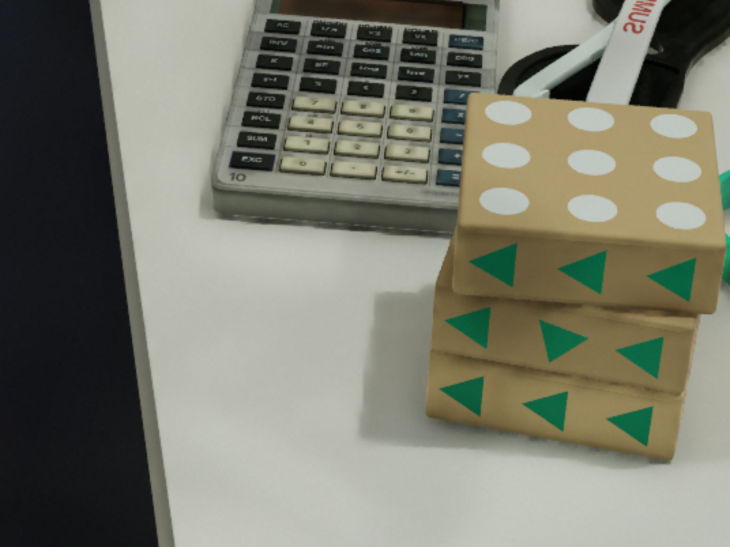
Straight-line distance, pixel (540, 51) to the grey calculator @ (358, 57): 55 millimetres.
Straight-line distance, the puzzle cube @ (560, 234) to pixel (706, 438): 67 millimetres.
Straight-line distance, pixel (525, 506) to pixel (270, 543): 55 millimetres.
Straight-line distance, pixel (85, 267) to pixel (198, 411): 785 millimetres.
